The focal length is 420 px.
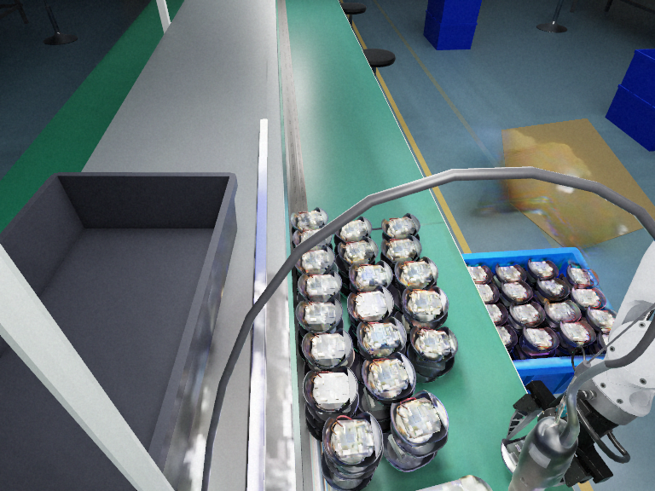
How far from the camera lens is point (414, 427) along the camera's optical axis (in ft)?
1.891

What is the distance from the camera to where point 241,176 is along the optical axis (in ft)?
2.884

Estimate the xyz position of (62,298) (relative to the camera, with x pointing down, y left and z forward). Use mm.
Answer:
(80, 395, 627)

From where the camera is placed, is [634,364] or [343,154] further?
[343,154]

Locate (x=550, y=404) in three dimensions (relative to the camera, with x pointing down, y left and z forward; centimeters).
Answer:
(22.5, -31.5, 59.4)

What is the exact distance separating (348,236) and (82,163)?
0.957 m

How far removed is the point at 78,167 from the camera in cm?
130.2

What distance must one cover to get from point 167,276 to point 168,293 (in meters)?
0.037

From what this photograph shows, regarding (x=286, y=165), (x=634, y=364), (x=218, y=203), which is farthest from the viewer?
(x=286, y=165)

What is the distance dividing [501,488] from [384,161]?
949mm

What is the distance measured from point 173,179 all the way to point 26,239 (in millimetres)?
222

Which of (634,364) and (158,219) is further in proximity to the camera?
(158,219)

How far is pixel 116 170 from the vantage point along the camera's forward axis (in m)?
0.889

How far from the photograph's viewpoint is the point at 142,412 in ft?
1.639

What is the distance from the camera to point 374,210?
1151 mm

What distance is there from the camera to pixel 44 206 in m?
0.646

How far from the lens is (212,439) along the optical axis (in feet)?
1.016
